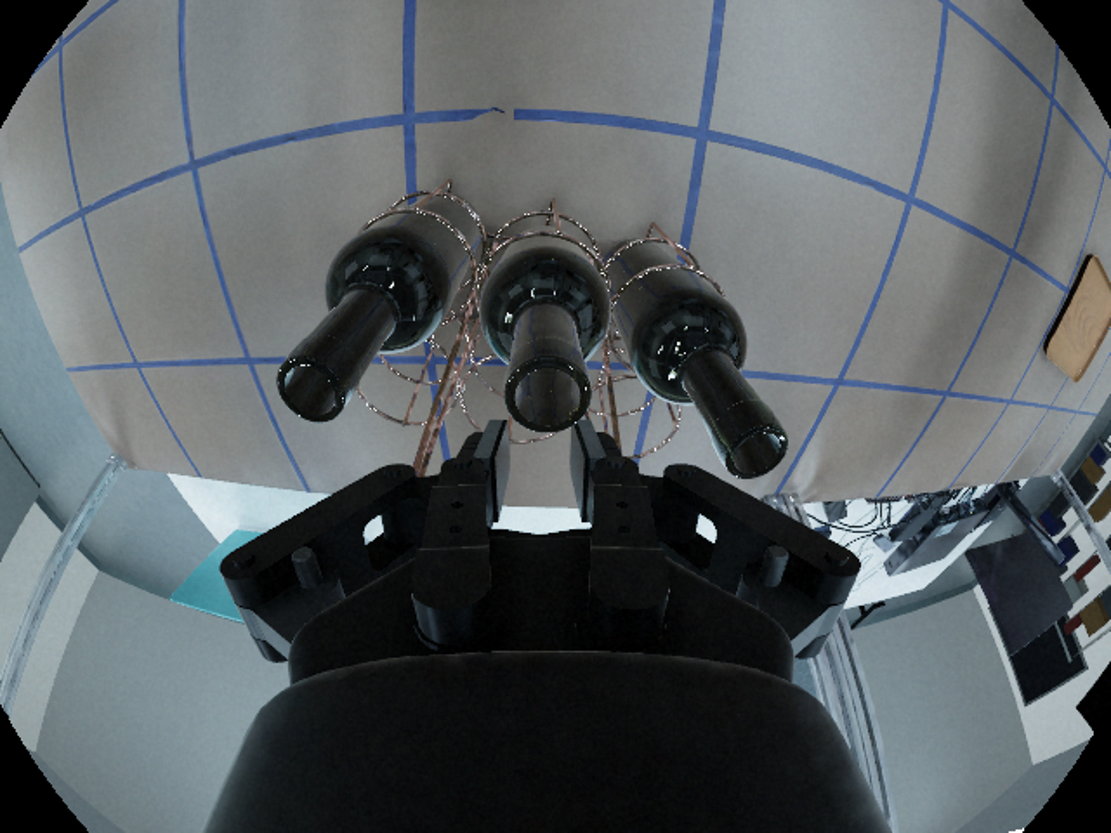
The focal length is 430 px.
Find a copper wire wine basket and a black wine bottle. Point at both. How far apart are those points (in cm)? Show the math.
Copper wire wine basket: pixel (476, 287), depth ≈ 26.1 cm
Black wine bottle: pixel (558, 335), depth ≈ 15.4 cm
Gap in the image plane ≈ 7.3 cm
Depth gap = 26.1 - 15.4 = 10.7 cm
Straight-line distance = √(gap in the image plane² + depth gap²) = √(7.3² + 10.7²) = 13.0 cm
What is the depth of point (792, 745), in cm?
2.1
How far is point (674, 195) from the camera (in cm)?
32.4
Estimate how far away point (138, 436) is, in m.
0.50
